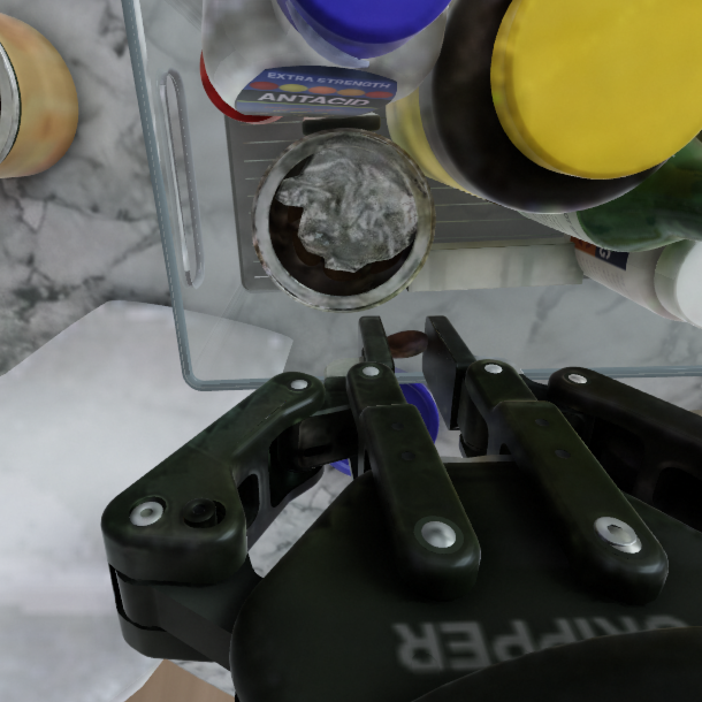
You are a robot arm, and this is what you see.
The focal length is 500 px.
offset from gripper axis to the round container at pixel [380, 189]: 0.2 inches to the right / 1.5 inches up
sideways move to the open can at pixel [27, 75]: 6.4 inches to the left
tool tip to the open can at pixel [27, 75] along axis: 4.3 inches
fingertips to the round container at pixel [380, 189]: 3.6 inches
